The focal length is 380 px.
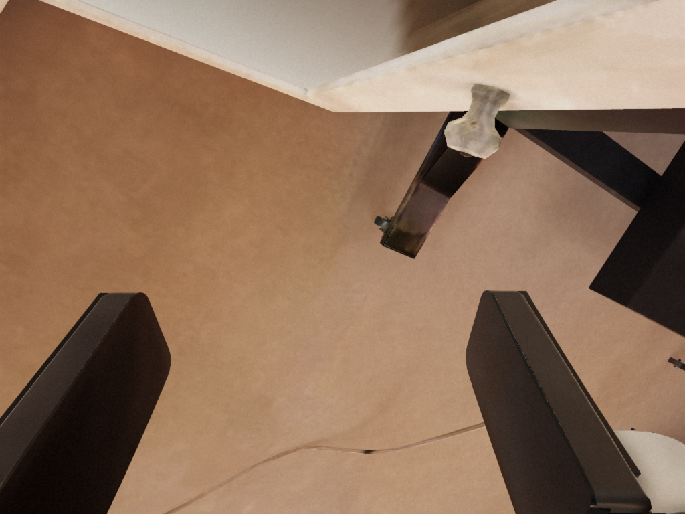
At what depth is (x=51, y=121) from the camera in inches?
23.39

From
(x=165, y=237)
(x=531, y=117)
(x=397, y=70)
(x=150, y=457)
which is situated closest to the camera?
(x=397, y=70)

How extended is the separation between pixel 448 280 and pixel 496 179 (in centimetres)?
24.5

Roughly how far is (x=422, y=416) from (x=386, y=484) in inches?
9.45

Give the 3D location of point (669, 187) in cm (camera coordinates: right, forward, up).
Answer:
(57.1, 66.7, 12.1)

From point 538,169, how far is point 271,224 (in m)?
0.586

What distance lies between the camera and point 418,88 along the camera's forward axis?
0.733 ft

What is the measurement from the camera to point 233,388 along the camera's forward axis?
0.840 meters

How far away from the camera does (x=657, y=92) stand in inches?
4.63

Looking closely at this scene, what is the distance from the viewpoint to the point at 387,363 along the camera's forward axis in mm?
919

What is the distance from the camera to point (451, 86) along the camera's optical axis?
0.635 feet

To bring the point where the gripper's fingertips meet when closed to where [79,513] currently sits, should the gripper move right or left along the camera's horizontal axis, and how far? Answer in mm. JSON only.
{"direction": "left", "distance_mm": 32}

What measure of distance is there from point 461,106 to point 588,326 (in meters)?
1.047

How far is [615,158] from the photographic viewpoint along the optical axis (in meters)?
0.652

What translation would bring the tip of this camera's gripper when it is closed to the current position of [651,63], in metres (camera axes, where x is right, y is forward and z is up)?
(0.087, 0.019, 0.062)

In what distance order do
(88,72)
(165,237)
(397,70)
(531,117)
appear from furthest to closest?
(165,237), (88,72), (531,117), (397,70)

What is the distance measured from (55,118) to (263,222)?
35.9 centimetres

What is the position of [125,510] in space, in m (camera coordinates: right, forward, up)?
(-0.503, 0.884, -0.588)

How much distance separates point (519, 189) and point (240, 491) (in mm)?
979

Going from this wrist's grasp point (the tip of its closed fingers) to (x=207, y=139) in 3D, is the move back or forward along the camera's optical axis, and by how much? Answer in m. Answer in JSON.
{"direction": "forward", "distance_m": 0.574}

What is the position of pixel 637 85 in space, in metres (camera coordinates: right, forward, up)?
(0.091, 0.117, 0.053)

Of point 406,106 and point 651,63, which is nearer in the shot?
point 651,63

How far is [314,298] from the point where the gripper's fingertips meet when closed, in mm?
735

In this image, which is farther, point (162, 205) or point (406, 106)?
point (162, 205)

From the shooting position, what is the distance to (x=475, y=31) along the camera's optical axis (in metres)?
0.138

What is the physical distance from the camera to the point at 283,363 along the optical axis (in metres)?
0.849

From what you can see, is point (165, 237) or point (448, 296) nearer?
point (165, 237)
